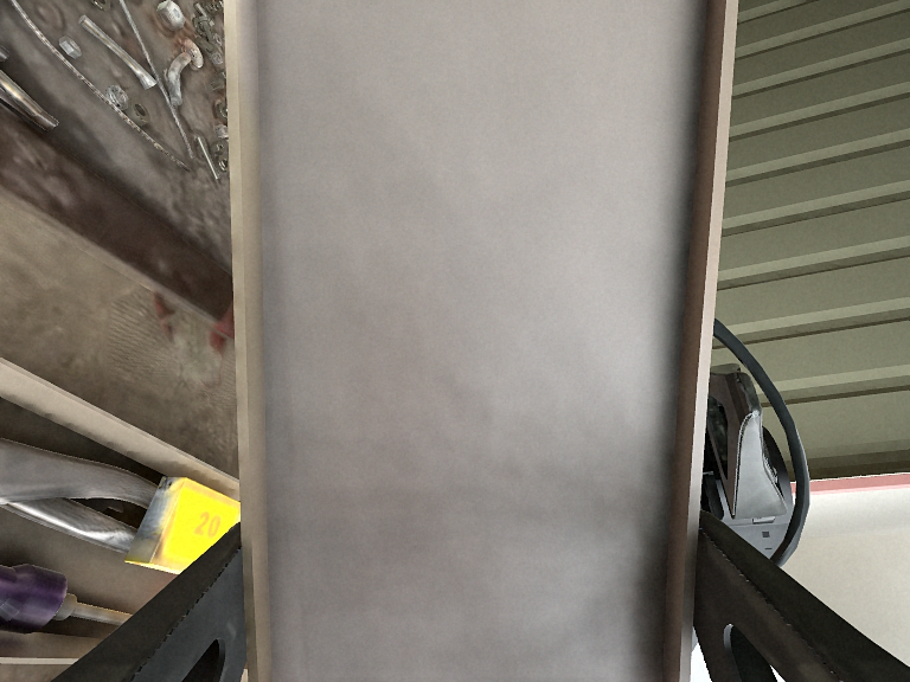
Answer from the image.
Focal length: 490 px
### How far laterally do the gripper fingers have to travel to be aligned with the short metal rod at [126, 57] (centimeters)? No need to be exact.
For the short metal rod at [126, 57]: 19 centimeters left.

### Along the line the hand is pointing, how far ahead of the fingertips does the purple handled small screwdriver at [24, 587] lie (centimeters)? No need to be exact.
Estimated 3 centimeters.

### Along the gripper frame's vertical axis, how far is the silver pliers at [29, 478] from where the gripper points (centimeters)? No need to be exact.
In the gripper frame, the vertical correction needed to align with the silver pliers at [29, 478] is 4 centimeters down.

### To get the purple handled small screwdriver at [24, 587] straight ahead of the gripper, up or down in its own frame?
In the end effector's frame, the vertical direction toward the purple handled small screwdriver at [24, 587] is down.

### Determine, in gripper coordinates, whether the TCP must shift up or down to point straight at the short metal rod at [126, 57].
For pointing at the short metal rod at [126, 57], the required vertical shift in the gripper frame is up.

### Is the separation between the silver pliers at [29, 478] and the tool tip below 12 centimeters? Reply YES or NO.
NO

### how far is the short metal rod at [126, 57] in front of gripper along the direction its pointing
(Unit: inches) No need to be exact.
I'd say 10 inches.

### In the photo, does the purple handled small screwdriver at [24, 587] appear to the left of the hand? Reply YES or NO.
YES

